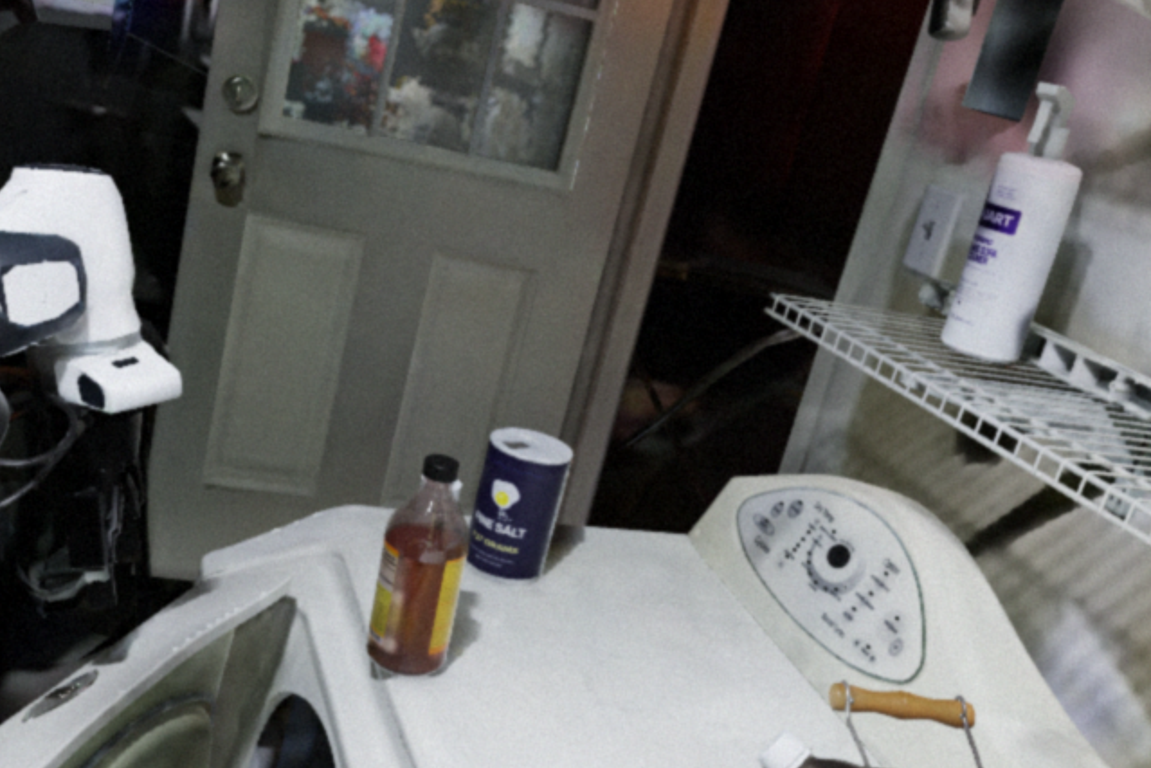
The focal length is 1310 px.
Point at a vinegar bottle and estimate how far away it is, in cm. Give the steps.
Position in the image: (431, 547)
Opposite edges: (398, 676), (439, 481)
Apparent size = √((439 - 398)² + (676 - 481)²) = 199 px
True size ≈ 17.1 cm
Depth = focal length × true size / apparent size = 1310 × 17.1 / 199 = 112.6 cm
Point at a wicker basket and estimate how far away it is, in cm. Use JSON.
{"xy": [960, 718], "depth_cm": 96.7}
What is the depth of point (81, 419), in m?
1.00
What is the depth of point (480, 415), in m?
2.67
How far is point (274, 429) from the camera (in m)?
2.59
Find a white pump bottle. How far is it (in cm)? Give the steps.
Position in the image: (991, 330)
Opposite edges: (976, 358), (1053, 128)
Apparent size = √((1053 - 976)² + (358 - 128)²) = 243 px
True size ≈ 23.4 cm
Depth = focal length × true size / apparent size = 1310 × 23.4 / 243 = 126.1 cm
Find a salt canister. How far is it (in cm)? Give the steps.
Position in the image: (532, 498)
Opposite edges: (497, 582), (535, 430)
Apparent size = √((535 - 497)² + (582 - 430)²) = 157 px
True size ≈ 15.8 cm
Depth = focal length × true size / apparent size = 1310 × 15.8 / 157 = 131.8 cm
